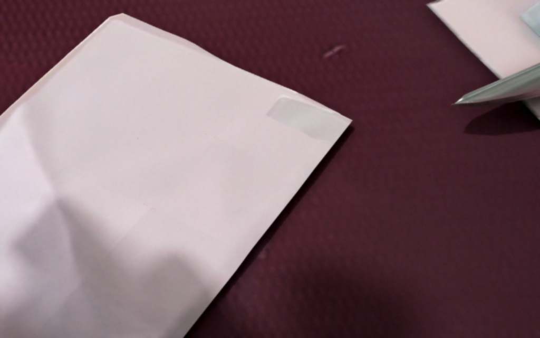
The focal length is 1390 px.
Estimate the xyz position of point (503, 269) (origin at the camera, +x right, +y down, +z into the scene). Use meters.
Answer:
(0.068, 0.029, 0.402)

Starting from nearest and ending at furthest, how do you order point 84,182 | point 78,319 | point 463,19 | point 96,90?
point 78,319 < point 84,182 < point 96,90 < point 463,19

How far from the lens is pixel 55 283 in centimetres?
38.3

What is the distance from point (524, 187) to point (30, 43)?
0.555 feet

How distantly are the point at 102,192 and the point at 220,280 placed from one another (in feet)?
0.16

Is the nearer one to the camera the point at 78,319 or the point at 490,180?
the point at 78,319

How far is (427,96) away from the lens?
452mm

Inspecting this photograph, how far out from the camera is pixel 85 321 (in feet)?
1.23

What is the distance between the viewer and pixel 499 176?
42.8 centimetres

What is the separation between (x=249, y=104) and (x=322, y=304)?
0.08 m

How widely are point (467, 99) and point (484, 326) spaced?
0.276 feet

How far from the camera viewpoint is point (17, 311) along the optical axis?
1.237 feet

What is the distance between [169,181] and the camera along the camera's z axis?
415mm

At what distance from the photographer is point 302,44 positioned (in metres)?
0.47

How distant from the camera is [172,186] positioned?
41.3 cm

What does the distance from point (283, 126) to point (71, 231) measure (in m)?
0.08

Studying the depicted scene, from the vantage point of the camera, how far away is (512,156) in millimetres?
434

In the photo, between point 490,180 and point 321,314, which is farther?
point 490,180

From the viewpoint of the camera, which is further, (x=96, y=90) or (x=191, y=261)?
(x=96, y=90)

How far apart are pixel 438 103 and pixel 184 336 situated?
4.87 inches

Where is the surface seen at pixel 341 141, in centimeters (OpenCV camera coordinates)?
(2.3, -0.9, 43.6)

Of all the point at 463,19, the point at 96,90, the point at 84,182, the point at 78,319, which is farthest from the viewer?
the point at 463,19

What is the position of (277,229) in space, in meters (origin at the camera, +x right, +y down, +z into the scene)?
(0.002, 0.018, 0.409)
